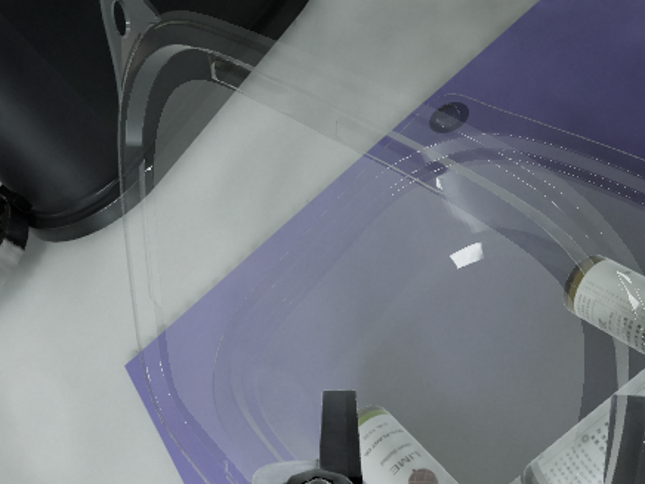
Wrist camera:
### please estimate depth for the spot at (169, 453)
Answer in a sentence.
The distance between the lens and the spot at (169, 453) is 354 millimetres.

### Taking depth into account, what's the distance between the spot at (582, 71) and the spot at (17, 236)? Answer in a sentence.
Between the spot at (582, 71) and the spot at (17, 236), the distance is 330 millimetres.

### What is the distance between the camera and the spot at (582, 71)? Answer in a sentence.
The camera is separated from the spot at (582, 71) by 374 millimetres.

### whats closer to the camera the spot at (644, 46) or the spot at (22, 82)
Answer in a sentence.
Of the spot at (644, 46) and the spot at (22, 82), the lower depth value goes to the spot at (644, 46).

